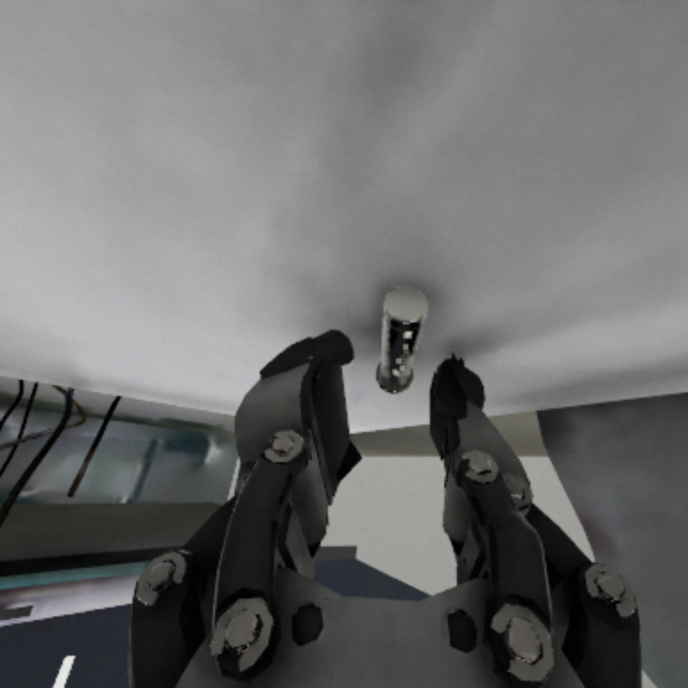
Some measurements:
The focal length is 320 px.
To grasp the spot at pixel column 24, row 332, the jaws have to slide left.
